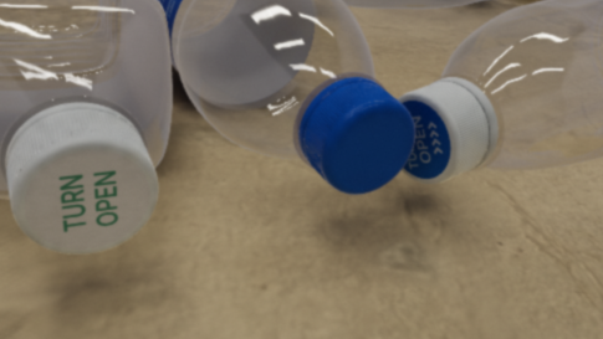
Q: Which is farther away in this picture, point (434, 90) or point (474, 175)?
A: Point (474, 175)
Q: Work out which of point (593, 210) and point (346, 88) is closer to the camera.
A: Point (346, 88)
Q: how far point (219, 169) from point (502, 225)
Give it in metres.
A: 0.096 m
